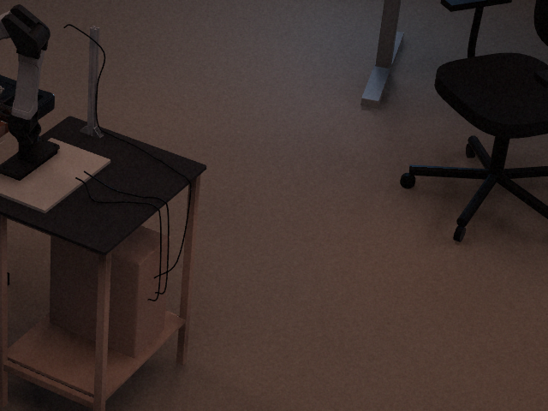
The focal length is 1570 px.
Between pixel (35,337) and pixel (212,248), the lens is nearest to pixel (35,337).
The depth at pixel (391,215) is 18.6 feet.
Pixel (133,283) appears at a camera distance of 14.5 feet.
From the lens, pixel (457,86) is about 18.0 feet away.
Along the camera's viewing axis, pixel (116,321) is 14.8 feet out.
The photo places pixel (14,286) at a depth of 16.7 feet.
